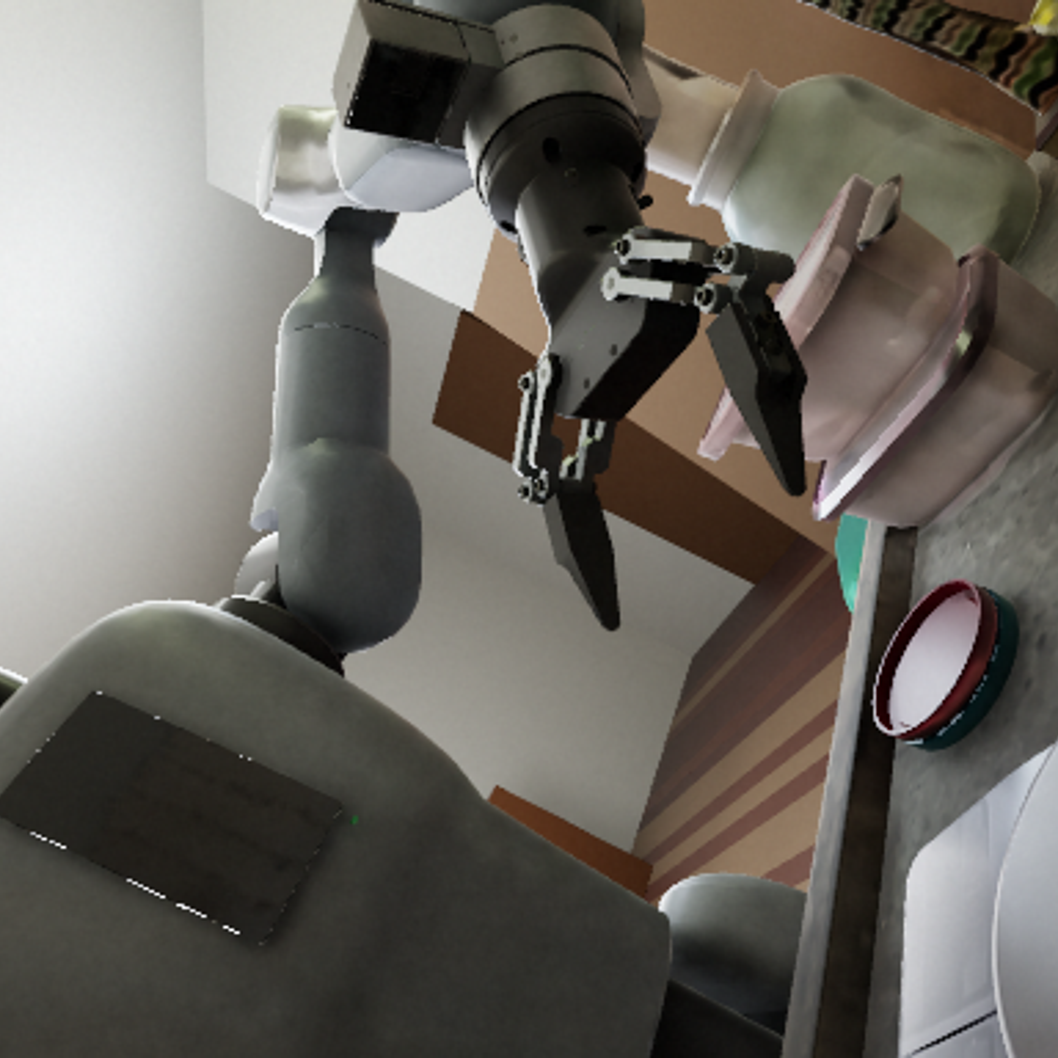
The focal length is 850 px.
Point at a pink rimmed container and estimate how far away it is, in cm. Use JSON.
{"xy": [1009, 359], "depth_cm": 43.3}
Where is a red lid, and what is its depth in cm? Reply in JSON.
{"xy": [943, 646], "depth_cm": 39.9}
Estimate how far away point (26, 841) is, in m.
0.384
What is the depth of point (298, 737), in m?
0.437
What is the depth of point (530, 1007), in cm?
39.8
